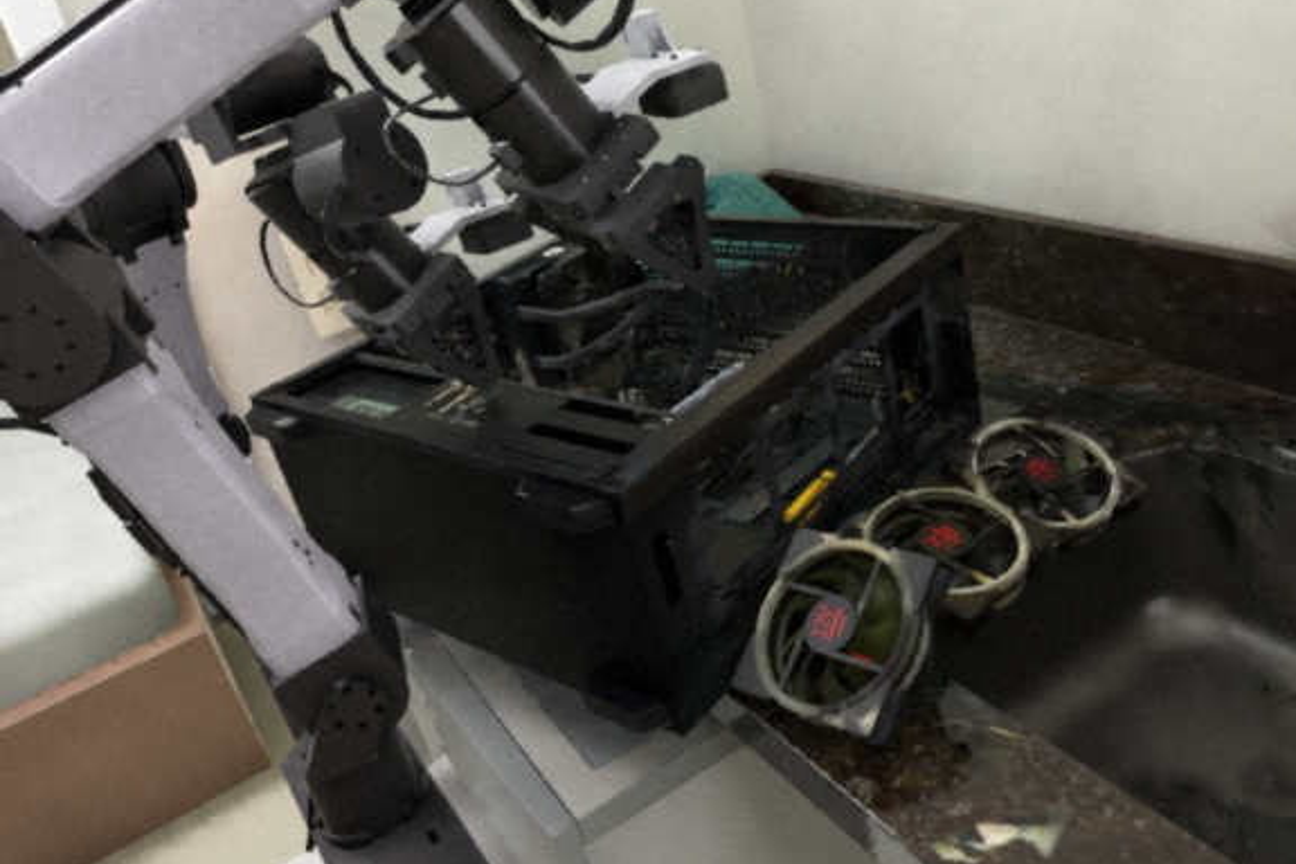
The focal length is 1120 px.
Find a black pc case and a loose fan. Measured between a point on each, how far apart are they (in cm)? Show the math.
Black pc case: at (480, 509), depth ≈ 75.9 cm
Loose fan: at (1096, 500), depth ≈ 89.1 cm
Gap in the image plane ≈ 46.3 cm
Depth gap = 89.1 − 75.9 = 13.2 cm
Total distance = √(gap in the image plane² + depth gap²) = √(46.3² + 13.2²) = 48.1 cm
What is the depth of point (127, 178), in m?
0.846
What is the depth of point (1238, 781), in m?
0.874
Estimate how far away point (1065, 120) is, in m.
1.093
